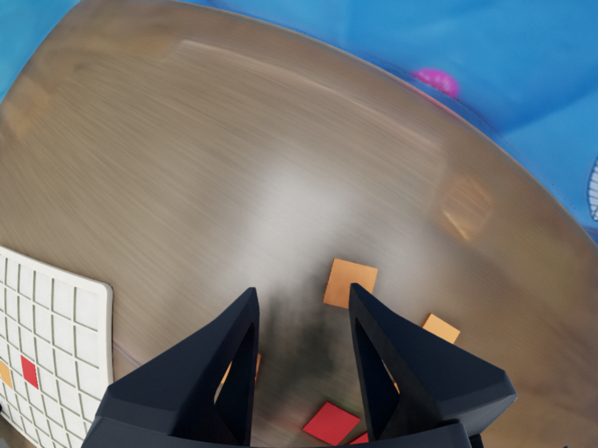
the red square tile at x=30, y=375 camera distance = 0.138 metres
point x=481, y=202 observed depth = 0.156 metres
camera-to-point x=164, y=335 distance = 0.151 metres
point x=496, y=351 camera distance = 0.141 metres
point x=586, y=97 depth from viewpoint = 0.095 metres
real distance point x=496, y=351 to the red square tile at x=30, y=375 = 0.384 metres
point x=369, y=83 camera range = 0.170 metres
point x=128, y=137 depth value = 0.171 metres
